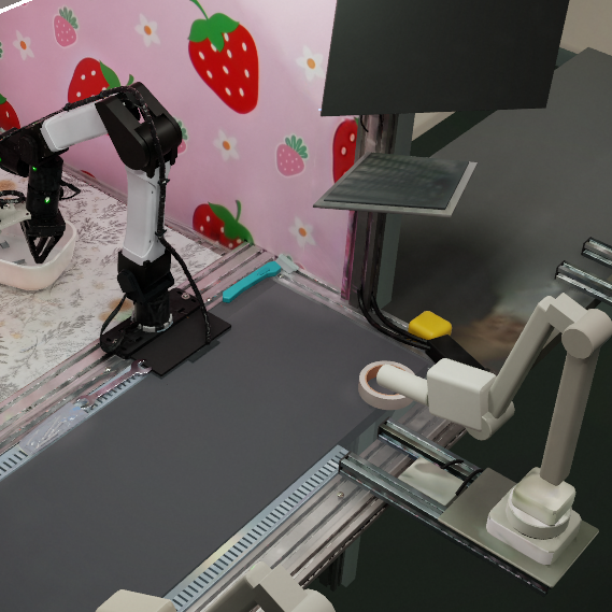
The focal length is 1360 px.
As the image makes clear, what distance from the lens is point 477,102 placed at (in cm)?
214.1

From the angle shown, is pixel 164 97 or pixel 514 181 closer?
pixel 164 97

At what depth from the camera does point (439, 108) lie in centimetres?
213.3

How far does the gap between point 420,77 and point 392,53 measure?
0.063 metres

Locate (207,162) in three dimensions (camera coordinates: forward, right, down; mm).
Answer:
(2598, -190, -274)

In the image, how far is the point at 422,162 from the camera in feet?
7.033

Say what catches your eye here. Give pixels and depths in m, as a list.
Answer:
- translucent plastic pack (73,412): 2.208 m
- yellow block (426,330): 2.395 m

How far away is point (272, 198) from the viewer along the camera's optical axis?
253.1cm

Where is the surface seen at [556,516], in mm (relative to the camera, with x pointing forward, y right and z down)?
(1949, 359, 302)

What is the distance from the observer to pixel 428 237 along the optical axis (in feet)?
8.831

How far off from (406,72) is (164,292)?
23.21 inches

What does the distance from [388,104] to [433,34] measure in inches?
5.07

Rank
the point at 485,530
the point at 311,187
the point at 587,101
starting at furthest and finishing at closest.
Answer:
the point at 587,101 > the point at 311,187 > the point at 485,530

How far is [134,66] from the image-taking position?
8.514 feet

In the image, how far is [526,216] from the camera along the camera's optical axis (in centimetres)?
277.2

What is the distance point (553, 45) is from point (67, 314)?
38.15 inches

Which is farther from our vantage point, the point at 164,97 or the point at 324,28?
the point at 164,97

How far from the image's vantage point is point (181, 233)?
2740mm
